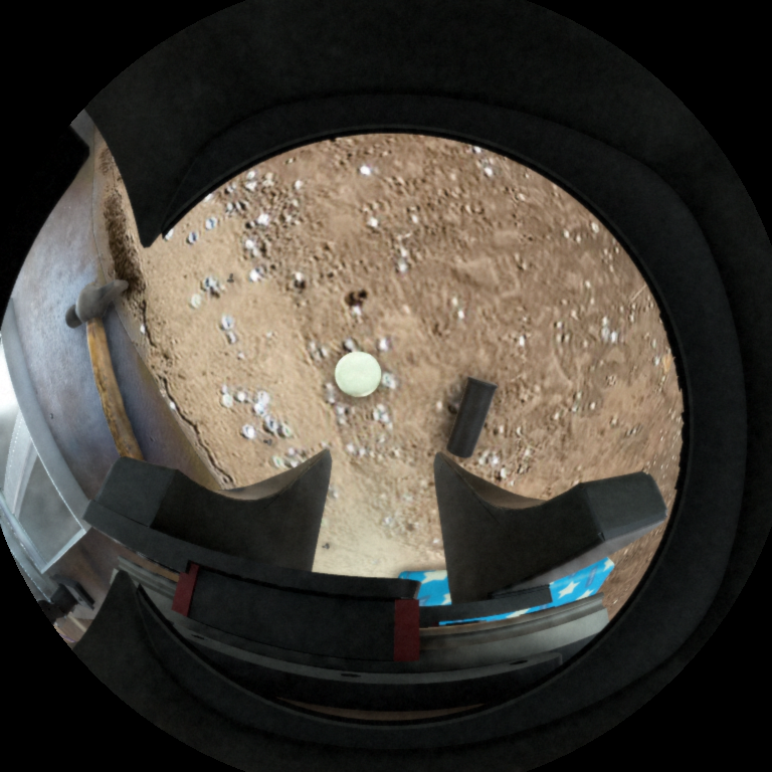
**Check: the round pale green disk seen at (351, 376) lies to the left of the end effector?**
yes

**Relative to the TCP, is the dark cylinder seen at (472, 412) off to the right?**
yes

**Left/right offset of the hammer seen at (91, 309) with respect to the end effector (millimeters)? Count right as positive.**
-270

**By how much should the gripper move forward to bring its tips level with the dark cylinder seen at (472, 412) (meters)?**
0.056

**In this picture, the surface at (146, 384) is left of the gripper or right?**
left

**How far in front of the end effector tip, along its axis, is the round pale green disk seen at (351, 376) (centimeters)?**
7.8

